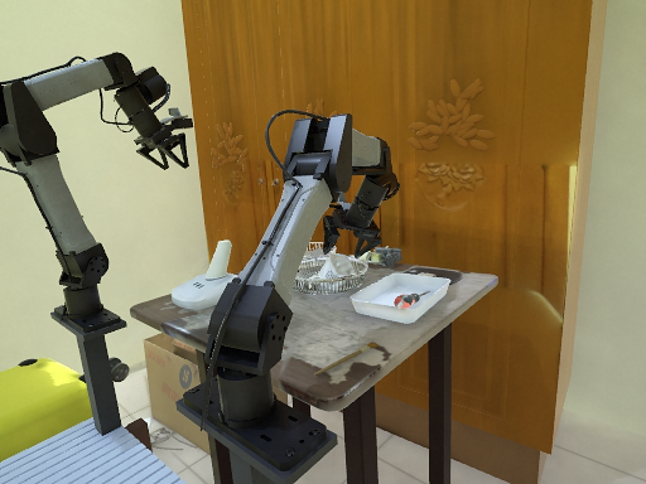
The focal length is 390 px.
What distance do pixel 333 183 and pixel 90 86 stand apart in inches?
23.19

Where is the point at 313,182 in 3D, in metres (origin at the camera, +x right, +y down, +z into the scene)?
(-0.014, -0.086, 0.563)

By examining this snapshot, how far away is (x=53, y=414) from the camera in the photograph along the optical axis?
3.048ft

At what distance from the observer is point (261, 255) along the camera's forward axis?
0.49 metres

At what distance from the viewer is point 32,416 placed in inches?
35.32

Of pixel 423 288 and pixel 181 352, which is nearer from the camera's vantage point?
pixel 423 288

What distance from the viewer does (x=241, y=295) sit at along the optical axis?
1.518 feet

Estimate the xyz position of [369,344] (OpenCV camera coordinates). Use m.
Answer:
(0.078, 0.175, 0.670)

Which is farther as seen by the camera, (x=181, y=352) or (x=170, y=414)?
(x=181, y=352)

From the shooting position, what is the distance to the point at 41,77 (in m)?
0.73

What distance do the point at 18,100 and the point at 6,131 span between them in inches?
2.59

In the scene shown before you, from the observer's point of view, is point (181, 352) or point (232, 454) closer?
point (232, 454)

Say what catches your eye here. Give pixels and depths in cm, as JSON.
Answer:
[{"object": "white plastic tray", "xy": [370, 299], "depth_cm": 87.6}]

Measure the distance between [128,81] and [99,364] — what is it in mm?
622

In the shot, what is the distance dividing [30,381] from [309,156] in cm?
97.4

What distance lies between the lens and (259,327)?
433 mm

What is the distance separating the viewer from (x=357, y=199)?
85.2 cm

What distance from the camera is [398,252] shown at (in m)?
1.15
